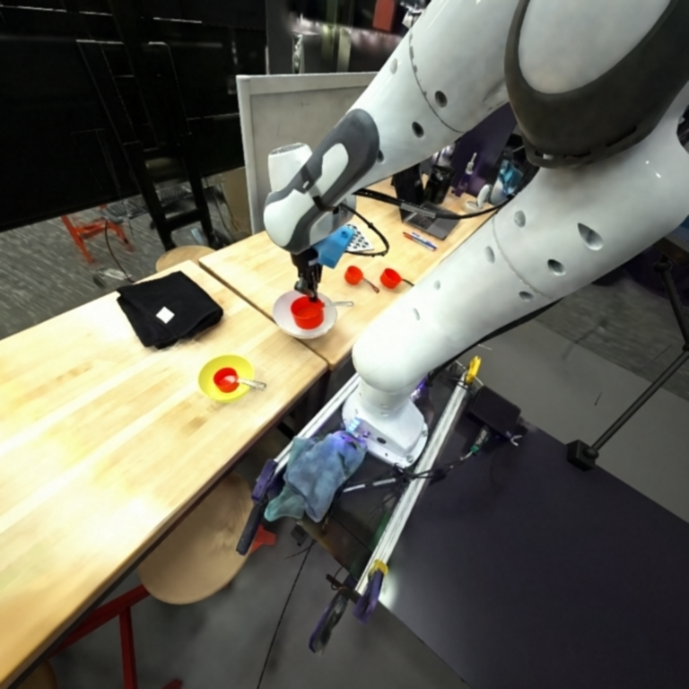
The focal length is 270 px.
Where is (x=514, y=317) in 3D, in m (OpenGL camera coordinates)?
(0.186, 0.030, -0.295)

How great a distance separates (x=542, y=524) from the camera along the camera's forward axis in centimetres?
62.5

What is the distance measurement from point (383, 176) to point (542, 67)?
200 millimetres

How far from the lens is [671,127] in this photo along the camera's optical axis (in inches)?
7.22

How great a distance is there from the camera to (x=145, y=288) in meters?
0.730

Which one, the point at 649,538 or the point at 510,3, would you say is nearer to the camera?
the point at 510,3

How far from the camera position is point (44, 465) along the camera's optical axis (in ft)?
1.636

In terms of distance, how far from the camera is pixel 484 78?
0.236 m

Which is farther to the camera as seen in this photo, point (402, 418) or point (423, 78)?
point (402, 418)

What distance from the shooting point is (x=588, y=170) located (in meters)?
0.196

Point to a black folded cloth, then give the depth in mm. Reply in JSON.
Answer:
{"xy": [174, 310], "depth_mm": 696}

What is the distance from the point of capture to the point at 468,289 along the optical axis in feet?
0.953

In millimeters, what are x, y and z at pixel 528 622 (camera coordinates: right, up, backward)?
(352, -530, -513)

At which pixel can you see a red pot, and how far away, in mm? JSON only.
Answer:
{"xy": [302, 318], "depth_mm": 696}

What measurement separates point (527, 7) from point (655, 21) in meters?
0.066

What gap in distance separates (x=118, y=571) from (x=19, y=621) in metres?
0.115

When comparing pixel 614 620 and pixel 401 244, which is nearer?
pixel 614 620

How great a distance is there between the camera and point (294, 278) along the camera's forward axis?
36.22 inches

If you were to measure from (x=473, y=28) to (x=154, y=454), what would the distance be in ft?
2.455
